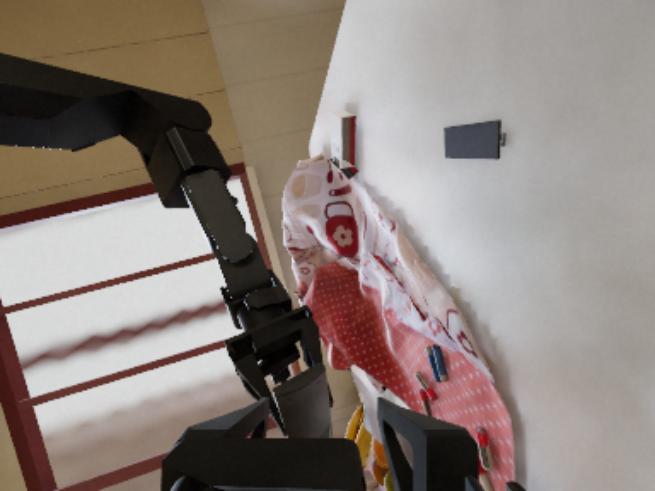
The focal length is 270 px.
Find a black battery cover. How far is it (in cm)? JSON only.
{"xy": [464, 138], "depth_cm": 20.0}
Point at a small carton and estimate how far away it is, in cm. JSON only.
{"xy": [343, 154], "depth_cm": 42.0}
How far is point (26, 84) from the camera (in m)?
0.286
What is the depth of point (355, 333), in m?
0.563
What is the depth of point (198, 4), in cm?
117.0
